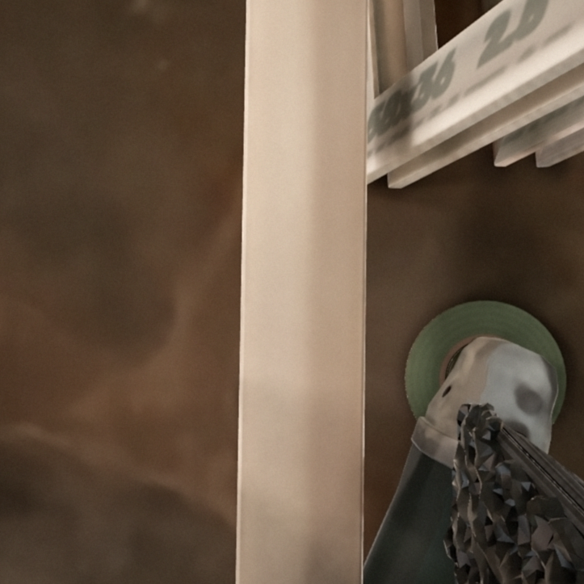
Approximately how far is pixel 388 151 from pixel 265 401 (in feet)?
1.269

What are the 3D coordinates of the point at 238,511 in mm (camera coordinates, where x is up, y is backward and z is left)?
(-30, -113, 7)

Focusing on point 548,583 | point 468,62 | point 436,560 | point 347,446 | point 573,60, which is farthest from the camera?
point 436,560

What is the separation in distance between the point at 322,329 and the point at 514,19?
0.994ft

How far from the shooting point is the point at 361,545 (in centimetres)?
11.3

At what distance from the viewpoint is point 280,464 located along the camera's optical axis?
0.113m

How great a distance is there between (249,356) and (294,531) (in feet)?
0.081

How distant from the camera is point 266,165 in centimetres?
11.4

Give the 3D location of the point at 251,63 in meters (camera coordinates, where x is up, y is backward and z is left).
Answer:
(0.032, -0.114, 0.006)

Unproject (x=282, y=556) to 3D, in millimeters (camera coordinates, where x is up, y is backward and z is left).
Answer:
(-36, -112, 1)

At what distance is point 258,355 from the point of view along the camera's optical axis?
0.371 ft

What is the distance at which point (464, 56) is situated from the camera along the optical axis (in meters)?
0.407

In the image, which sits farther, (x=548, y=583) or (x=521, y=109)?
(x=521, y=109)

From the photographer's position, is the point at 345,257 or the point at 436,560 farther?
the point at 436,560

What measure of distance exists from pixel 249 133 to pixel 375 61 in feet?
1.348

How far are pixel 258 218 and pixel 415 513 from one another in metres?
0.373

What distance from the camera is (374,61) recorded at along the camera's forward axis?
50.2 cm

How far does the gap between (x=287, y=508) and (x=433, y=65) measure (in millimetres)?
364

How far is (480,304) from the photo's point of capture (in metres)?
0.526

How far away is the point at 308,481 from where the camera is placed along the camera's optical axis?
113 mm

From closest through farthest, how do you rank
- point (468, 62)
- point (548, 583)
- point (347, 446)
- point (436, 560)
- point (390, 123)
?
point (548, 583)
point (347, 446)
point (468, 62)
point (436, 560)
point (390, 123)

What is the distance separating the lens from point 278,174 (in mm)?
114

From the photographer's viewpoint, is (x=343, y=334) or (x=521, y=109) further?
(x=521, y=109)
